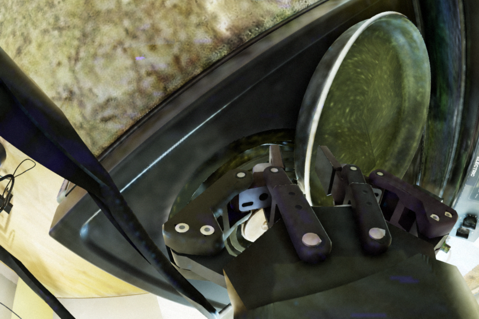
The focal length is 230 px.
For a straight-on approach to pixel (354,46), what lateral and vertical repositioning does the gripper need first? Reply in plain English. The sideways and vertical offset from the gripper's axis to pixel (354,46) is 7.5 cm to the right and 8.8 cm up.
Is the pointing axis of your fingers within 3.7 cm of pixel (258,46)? No.
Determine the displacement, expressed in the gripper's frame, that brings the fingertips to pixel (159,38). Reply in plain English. The hand-frame displacement from the fingertips to pixel (159,38) is 12.2 cm to the left, 9.3 cm up and 5.1 cm forward.
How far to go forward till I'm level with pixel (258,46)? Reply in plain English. The approach-axis offset between the TCP and pixel (258,46) is 6.6 cm.
